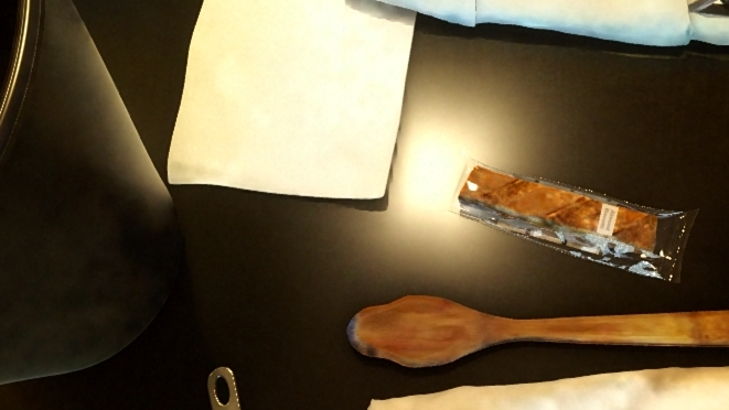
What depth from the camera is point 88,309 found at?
354 millimetres

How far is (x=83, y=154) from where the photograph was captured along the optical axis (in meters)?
0.285

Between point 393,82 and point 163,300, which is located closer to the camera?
point 163,300

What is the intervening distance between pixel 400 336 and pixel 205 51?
260 mm

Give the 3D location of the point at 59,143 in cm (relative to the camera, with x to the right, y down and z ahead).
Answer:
(-11.3, -2.3, 26.2)

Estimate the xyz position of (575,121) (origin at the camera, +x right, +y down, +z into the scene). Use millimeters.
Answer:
(145, -57, 481)

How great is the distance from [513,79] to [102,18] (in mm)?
323

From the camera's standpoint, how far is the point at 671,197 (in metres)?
0.456

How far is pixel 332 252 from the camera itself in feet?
1.552

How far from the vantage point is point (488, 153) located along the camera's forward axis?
482 mm

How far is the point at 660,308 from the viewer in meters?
0.435

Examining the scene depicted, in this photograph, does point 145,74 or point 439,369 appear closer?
point 439,369

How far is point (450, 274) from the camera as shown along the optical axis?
45.8 centimetres

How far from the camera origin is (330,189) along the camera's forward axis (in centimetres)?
48.0

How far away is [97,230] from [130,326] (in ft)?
0.455

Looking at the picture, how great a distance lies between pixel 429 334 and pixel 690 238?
0.587 feet

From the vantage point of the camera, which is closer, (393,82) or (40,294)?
(40,294)
